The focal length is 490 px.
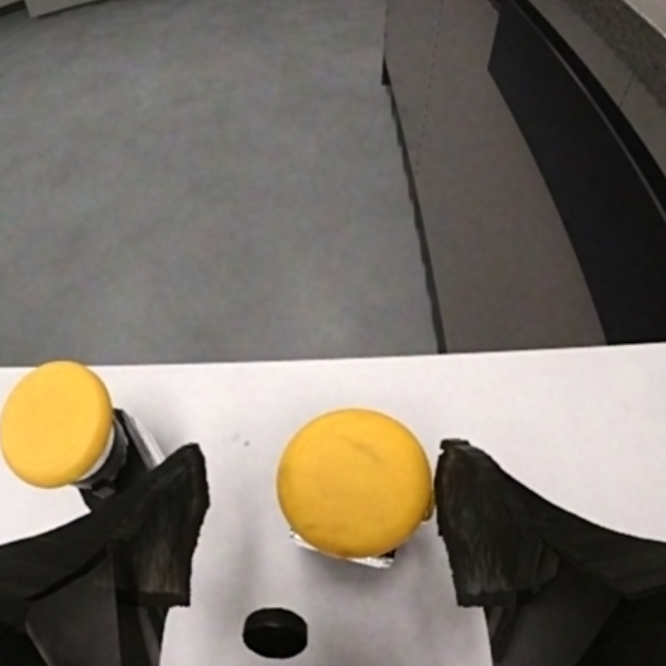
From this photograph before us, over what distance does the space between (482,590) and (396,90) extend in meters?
1.46

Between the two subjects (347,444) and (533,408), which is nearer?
(347,444)

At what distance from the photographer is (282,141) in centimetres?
143.0

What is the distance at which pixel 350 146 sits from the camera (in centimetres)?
141.4

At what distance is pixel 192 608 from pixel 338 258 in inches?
42.19

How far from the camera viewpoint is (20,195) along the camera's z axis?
1356mm

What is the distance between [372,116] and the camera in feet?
4.92

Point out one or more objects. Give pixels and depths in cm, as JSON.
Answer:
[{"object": "yellow button", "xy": [338, 467], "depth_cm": 10.9}]

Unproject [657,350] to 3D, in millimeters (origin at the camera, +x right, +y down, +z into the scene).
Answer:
(164, 9, 208)

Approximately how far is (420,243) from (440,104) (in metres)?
0.42

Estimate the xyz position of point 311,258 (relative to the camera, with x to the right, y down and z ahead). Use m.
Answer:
(-0.053, -0.183, 1.186)

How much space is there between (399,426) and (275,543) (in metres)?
0.09

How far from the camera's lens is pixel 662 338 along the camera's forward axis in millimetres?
283

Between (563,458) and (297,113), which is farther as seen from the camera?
(297,113)

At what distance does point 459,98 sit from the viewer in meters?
0.72

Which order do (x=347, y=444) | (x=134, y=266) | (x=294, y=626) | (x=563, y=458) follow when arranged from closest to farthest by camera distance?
(x=294, y=626), (x=347, y=444), (x=563, y=458), (x=134, y=266)

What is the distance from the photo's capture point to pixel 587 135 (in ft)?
1.18

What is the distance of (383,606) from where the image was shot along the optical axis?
0.15 m
